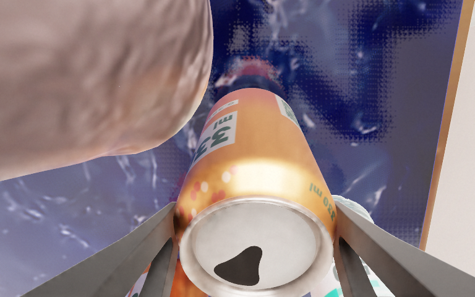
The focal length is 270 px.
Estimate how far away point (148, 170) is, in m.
0.23
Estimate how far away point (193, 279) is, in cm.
10.1
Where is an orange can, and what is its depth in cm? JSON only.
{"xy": [224, 207], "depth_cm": 9.0}
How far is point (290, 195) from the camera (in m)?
0.09
